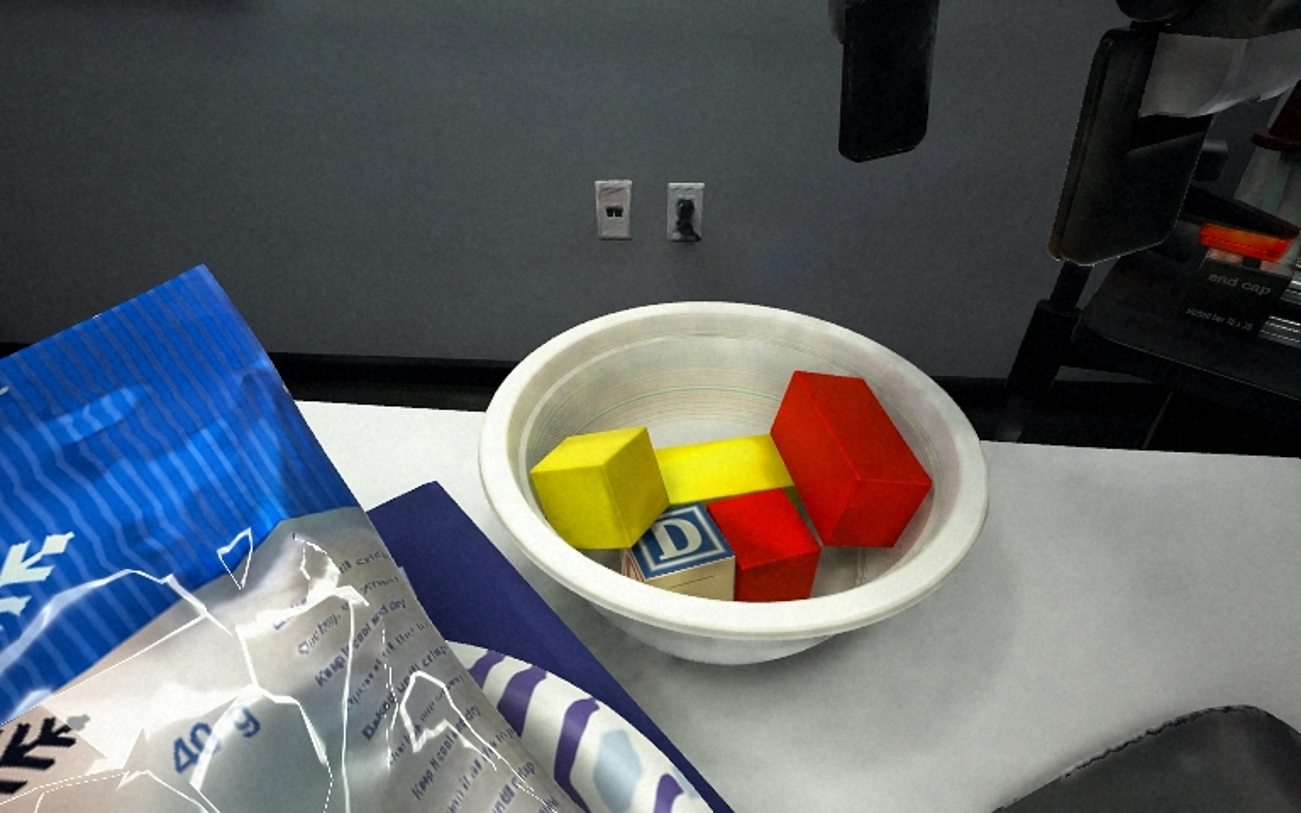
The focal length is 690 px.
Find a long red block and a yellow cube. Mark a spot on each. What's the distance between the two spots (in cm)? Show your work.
Long red block: pixel (849, 507), depth ≈ 20.6 cm
Yellow cube: pixel (581, 485), depth ≈ 20.5 cm
Difference across the image ≈ 8.0 cm
Depth difference = 20.6 - 20.5 = 0.1 cm
Distance = sqrt(difference across the image^2 + depth difference^2) = sqrt(8.0^2 + 0.1^2) = 8.0 cm
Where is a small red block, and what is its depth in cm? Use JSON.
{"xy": [775, 554], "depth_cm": 21.4}
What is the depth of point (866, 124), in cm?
17.3
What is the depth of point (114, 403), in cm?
12.3
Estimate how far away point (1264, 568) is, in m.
0.255
